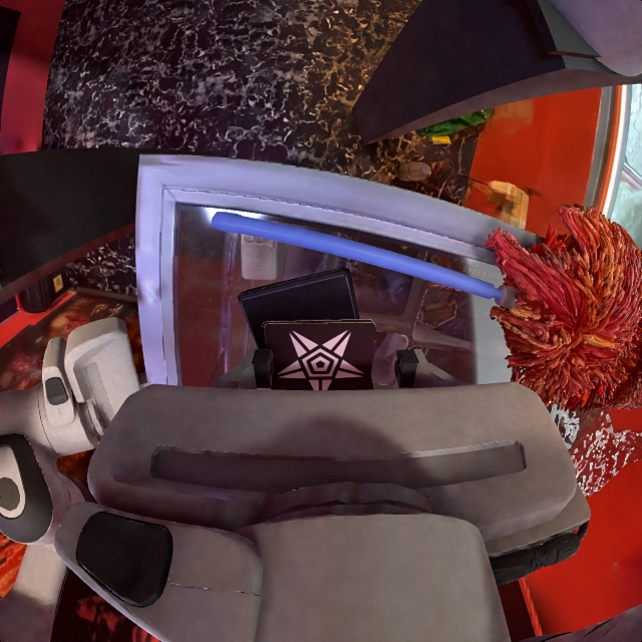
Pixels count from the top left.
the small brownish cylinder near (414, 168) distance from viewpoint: 37.8 in.
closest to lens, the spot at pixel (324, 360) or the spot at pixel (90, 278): The spot at pixel (324, 360).
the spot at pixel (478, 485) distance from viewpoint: 3.4 in.
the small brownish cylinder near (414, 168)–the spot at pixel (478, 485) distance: 42.8 in.
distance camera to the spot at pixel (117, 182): 15.2 in.
